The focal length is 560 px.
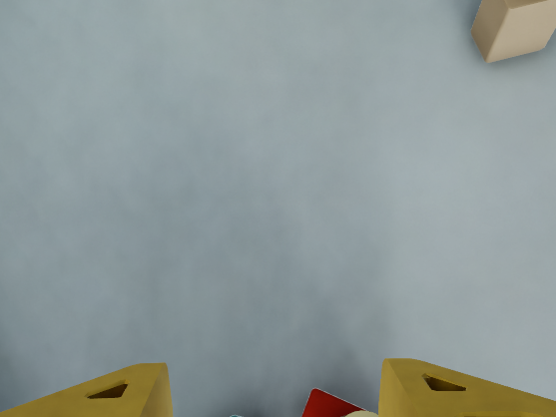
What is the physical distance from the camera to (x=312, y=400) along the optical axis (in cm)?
18.7

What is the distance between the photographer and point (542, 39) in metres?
0.28

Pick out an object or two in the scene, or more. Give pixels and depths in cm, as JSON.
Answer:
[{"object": "beige polish bottle", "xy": [517, 22], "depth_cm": 25.7}]

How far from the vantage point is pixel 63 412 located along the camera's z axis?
0.07m

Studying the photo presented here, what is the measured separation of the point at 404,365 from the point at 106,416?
0.04 meters

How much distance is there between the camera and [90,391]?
0.247ft

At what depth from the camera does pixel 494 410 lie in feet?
0.23

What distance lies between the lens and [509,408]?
7.0 cm

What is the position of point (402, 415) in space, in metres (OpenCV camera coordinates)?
(0.017, 0.028, 0.077)

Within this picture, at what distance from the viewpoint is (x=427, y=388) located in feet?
0.25

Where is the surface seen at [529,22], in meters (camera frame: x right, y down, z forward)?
(0.115, -0.085, 0.260)

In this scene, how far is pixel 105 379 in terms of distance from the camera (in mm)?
79

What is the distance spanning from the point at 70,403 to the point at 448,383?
0.05 m
